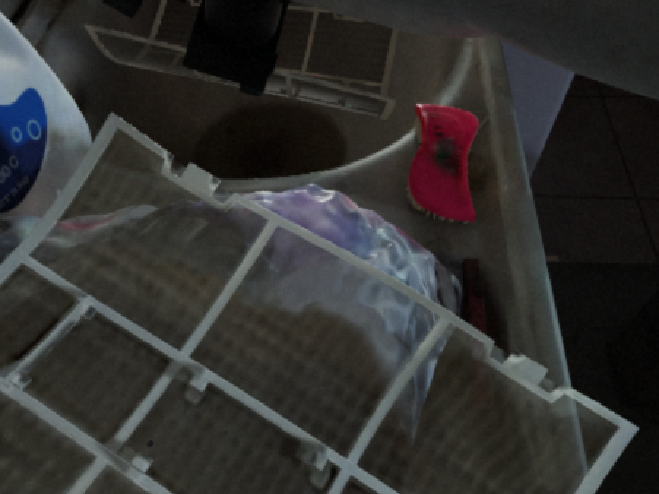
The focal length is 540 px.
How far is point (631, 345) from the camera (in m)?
0.953
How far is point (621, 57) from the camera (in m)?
0.161
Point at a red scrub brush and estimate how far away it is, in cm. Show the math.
Position in the image: (444, 190)
Endpoints: (412, 162), (467, 164)
Apparent size = sqrt((467 - 412)^2 + (164 - 162)^2) = 55 px
Real size ≈ 3.9 cm
Distance = focal length * real size / apparent size = 540 * 3.9 / 55 = 38.3 cm
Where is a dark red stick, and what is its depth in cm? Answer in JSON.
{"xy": [472, 288], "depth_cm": 35.5}
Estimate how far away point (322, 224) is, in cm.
31.7
